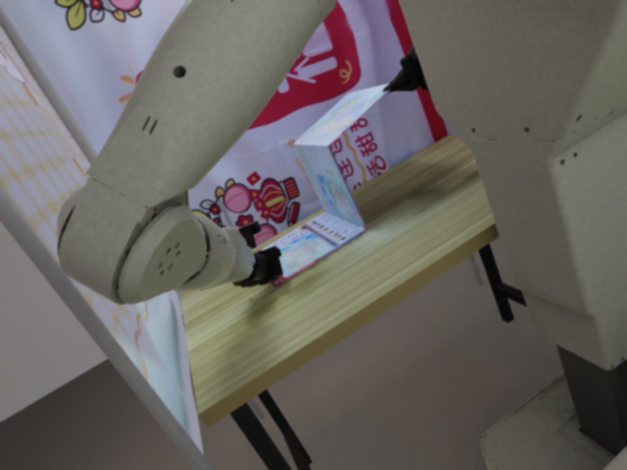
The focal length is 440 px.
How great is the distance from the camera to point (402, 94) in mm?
1353

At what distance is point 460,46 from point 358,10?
0.796m

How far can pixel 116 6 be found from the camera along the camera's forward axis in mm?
1089

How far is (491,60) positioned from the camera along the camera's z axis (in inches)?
22.35

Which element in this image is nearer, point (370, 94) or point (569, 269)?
point (569, 269)

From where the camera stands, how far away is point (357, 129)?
4.460 feet

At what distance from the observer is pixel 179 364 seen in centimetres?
97.3

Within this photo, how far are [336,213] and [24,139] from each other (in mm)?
732

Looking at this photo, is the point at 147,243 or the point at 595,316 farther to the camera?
the point at 595,316

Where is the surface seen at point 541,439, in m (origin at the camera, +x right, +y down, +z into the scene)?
(0.493, 0.442, 0.944)

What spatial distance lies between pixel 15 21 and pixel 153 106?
3.122 ft

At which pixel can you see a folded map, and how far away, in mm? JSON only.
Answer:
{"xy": [300, 243], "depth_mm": 1163}

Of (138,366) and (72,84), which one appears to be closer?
(138,366)

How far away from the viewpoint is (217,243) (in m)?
0.556

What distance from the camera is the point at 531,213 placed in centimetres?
65.5

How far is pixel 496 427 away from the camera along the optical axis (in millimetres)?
1014

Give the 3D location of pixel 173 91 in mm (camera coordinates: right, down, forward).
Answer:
(-116, -119, 361)

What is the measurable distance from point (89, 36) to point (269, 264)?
73.7 centimetres
